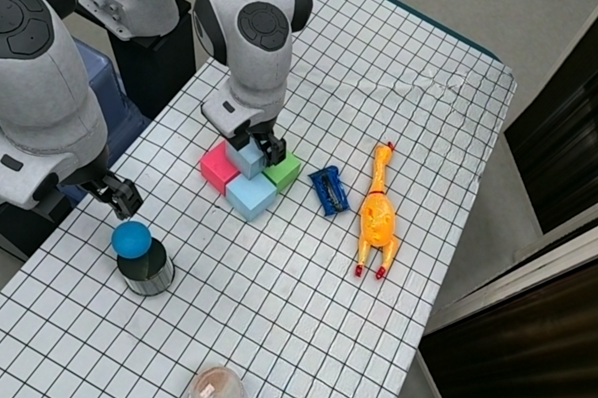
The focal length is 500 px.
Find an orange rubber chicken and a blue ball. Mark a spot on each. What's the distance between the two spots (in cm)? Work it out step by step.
Orange rubber chicken: pixel (373, 216), depth ≈ 101.4 cm
Blue ball: pixel (134, 246), depth ≈ 81.1 cm
Offset across the image ≈ 40.1 cm
Depth offset = 101.4 - 81.1 = 20.3 cm
Distance = sqrt(offset across the image^2 + depth offset^2) = sqrt(40.1^2 + 20.3^2) = 44.9 cm
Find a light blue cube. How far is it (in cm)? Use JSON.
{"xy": [261, 195], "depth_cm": 97.8}
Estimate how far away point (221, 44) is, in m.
0.698
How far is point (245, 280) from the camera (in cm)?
97.5
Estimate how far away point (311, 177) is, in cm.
108.6
